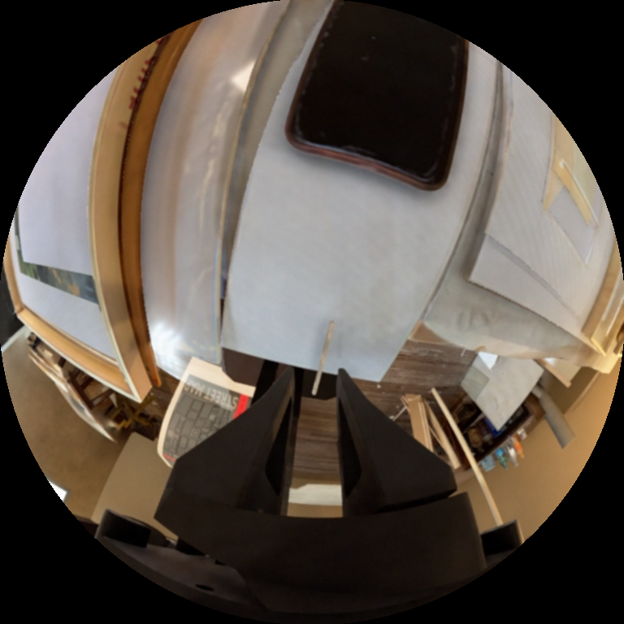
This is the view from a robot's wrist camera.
Quick one: point (470, 386) nearer the lens than the clear plastic sheet near (187, 125)?
no

What's the range from the camera to the black smartphone near (370, 95)?
0.054 metres

Less than 0.2 metres from the camera: is that where the brown board near (132, 224) is?
yes

Ranking point (513, 392) and point (248, 412) by distance from the camera, which comes out farther?
point (513, 392)

